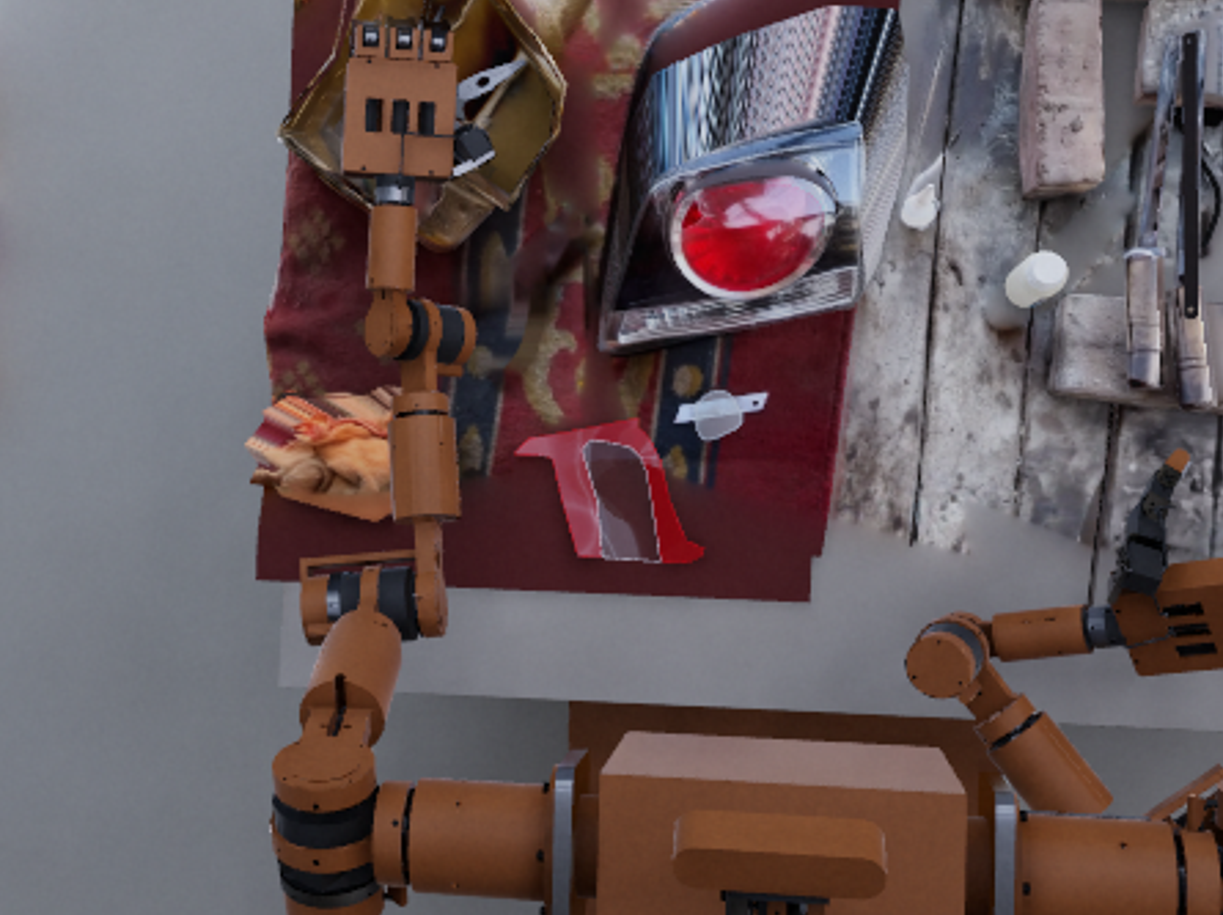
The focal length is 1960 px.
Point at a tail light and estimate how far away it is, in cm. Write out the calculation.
Location: (792, 196)
Edge pixels: (742, 329), (776, 22)
Size in pixels = sqrt((776 - 742)^2 + (329 - 22)^2) = 309 px
True size ≈ 33.4 cm
Distance from the camera = focal length * true size / size in pixels = 1960 * 33.4 / 309 = 211.9 cm
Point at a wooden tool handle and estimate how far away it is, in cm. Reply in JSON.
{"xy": [1194, 394], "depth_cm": 199.3}
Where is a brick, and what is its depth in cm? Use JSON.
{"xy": [1062, 15], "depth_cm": 202.0}
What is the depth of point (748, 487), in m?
2.187
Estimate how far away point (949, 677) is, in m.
1.943
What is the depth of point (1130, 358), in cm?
201.2
